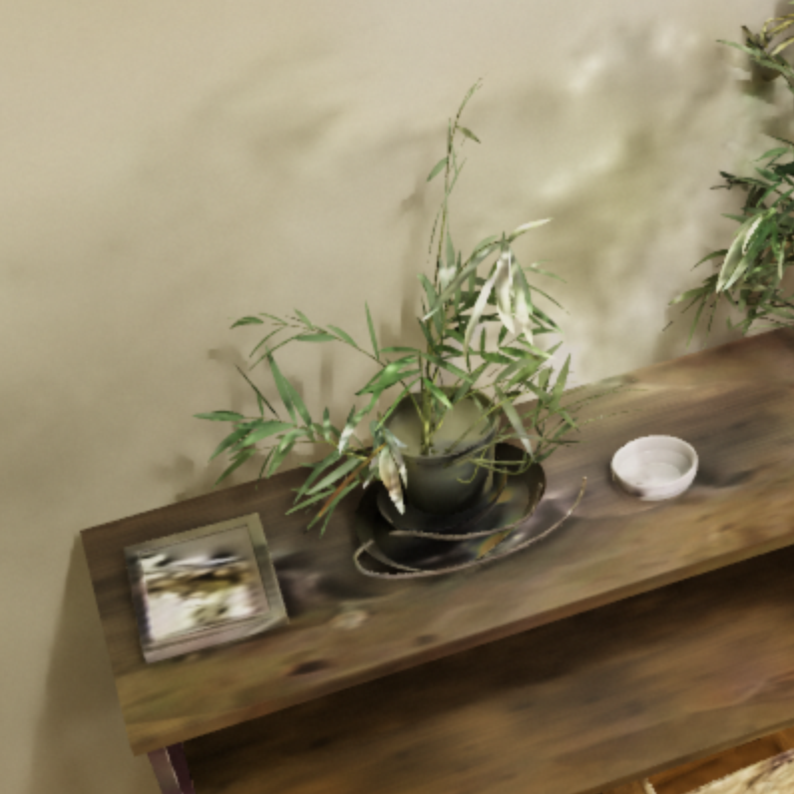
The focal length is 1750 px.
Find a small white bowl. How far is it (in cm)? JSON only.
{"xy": [639, 463], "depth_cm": 193.6}
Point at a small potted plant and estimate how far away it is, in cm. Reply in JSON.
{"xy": [427, 427], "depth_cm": 181.5}
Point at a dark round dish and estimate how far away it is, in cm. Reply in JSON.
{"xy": [517, 501], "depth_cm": 190.7}
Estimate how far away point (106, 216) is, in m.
1.753
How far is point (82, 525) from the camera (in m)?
1.950
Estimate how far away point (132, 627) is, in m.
1.799
